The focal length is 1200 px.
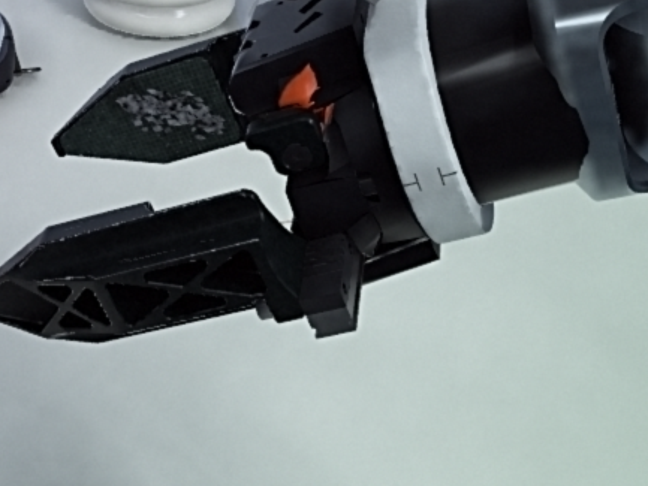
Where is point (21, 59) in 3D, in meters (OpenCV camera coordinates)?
(-0.207, -0.126, 0.814)

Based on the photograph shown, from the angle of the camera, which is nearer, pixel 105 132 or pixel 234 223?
pixel 234 223

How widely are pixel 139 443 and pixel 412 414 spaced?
0.126 m

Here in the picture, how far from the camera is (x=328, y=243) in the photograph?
25.7 cm

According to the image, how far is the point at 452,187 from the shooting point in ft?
0.822

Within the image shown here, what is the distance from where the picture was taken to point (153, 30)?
0.847 metres

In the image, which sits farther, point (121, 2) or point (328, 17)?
point (121, 2)

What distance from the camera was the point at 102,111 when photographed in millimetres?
323

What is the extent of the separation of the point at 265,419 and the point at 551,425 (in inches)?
5.19

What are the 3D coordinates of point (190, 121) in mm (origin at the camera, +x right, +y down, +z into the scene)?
(-36, -33, 322)

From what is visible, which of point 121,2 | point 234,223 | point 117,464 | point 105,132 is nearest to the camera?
point 234,223

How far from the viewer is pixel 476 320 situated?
619 millimetres

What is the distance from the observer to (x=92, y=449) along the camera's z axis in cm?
51.5

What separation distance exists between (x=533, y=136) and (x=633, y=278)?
435mm

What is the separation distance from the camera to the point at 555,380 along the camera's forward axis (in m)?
0.586

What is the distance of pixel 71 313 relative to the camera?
0.269 m

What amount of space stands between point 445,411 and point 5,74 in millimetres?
378

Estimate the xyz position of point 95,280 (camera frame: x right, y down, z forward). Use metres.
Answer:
(-0.048, 0.008, 0.249)

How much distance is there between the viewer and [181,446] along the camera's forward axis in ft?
1.714

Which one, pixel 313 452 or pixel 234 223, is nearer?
pixel 234 223

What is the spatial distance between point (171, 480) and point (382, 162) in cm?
29.0

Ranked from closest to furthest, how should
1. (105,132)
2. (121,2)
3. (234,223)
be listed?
(234,223) < (105,132) < (121,2)

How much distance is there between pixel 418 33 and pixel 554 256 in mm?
451
